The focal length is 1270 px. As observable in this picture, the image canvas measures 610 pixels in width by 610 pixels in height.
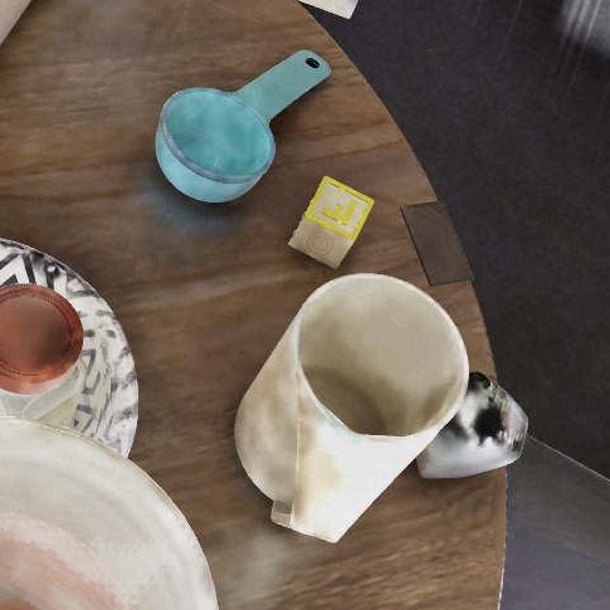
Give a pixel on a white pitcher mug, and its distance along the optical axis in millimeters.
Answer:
(371, 330), 599 millimeters

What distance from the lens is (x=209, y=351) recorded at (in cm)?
63.7

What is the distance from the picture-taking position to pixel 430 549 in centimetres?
62.4

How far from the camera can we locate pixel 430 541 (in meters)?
0.625

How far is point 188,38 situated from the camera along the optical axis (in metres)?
0.727

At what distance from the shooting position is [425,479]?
64.1cm

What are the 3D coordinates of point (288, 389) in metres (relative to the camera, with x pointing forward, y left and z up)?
(0.539, 0.007, -0.036)

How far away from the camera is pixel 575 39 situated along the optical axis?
2.326 meters

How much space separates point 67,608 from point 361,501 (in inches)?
5.10

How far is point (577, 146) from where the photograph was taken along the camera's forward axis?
2210 mm

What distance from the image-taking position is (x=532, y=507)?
1.440 m

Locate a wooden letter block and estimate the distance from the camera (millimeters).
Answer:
[345, 216], 662 millimeters

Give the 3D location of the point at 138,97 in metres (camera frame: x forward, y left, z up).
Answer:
(0.697, 0.090, 0.113)
